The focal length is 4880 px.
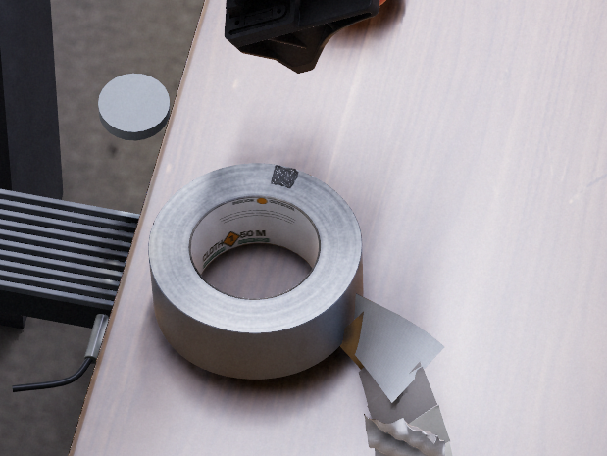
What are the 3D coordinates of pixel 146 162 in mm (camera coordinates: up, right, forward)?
(56, -134, 4174)

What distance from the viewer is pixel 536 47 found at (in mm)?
3175

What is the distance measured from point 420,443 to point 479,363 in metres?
0.116

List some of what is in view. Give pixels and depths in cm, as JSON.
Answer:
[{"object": "grey duct tape", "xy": [396, 389], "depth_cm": 300.3}]

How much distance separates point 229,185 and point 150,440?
6.71 inches

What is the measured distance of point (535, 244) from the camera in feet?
10.141

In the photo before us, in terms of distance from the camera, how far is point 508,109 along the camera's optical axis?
314.8cm

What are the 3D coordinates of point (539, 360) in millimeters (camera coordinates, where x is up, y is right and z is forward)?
(-82, 147, 3044)

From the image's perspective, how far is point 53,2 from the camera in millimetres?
4266

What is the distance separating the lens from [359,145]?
10.276 ft

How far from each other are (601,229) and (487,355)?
0.392ft

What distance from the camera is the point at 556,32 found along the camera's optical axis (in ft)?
10.439

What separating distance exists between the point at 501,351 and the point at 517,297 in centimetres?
4.1

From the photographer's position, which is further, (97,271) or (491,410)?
(97,271)

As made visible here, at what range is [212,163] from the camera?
3124 mm

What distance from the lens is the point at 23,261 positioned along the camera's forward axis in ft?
12.125
